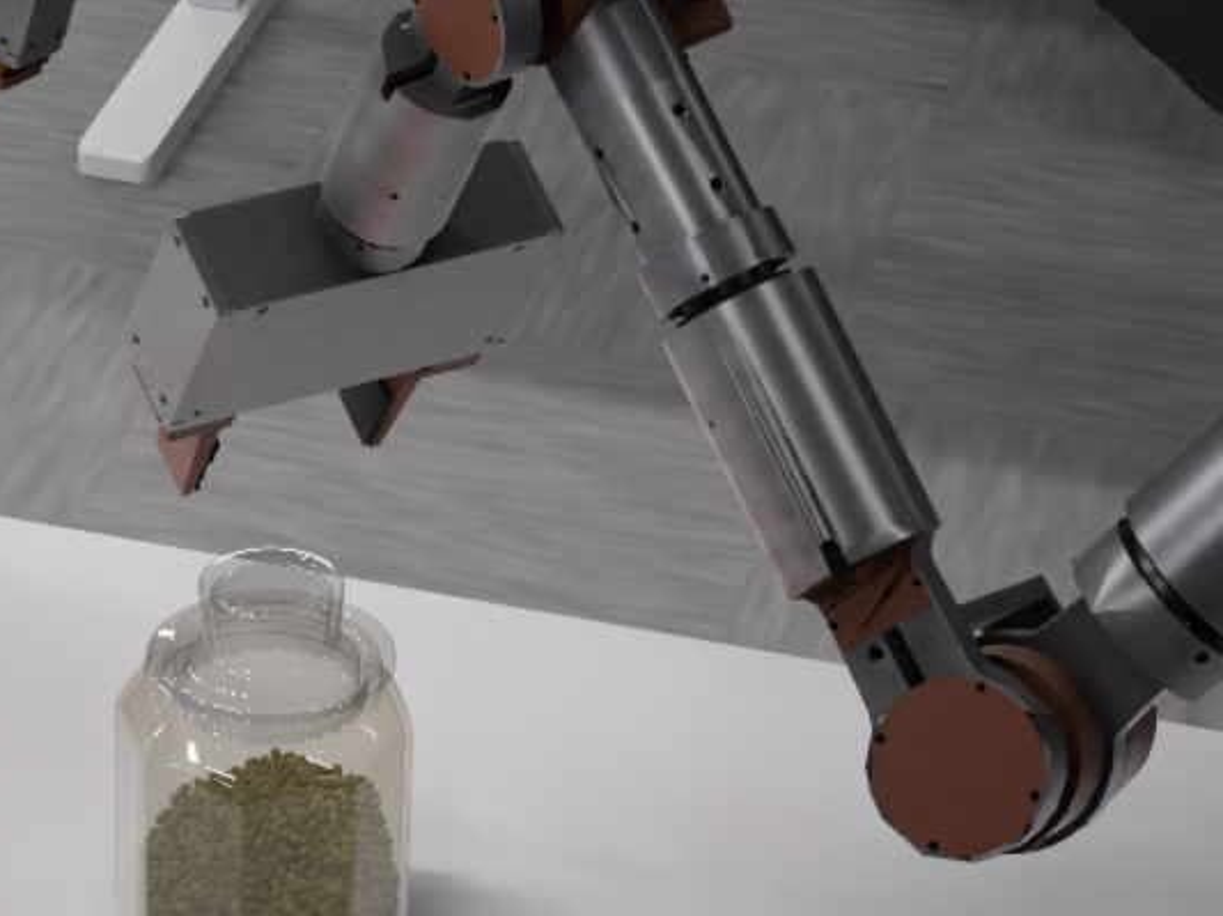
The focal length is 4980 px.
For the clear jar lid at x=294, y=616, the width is 0.08 meters.
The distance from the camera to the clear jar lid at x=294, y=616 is 1.95 meters.
